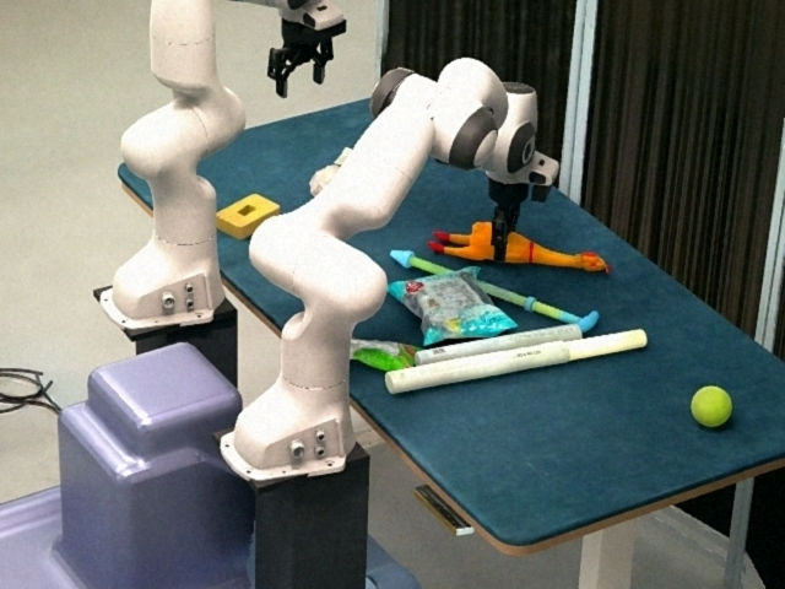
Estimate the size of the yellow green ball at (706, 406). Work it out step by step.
Real span ≈ 6.7 cm
Endpoints: (691, 406), (732, 406)
Span in the image = 732 − 691 = 41 px
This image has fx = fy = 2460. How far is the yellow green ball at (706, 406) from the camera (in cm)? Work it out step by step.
Distance from the camera = focal length × real span ÷ span in the image = 2460 × 6.7 ÷ 41 = 402.0 cm
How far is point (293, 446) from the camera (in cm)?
395.1
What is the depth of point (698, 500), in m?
4.934
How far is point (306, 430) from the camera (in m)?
3.959
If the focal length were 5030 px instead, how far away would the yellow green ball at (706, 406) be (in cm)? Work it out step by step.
Distance from the camera = focal length × real span ÷ span in the image = 5030 × 6.7 ÷ 41 = 822.0 cm
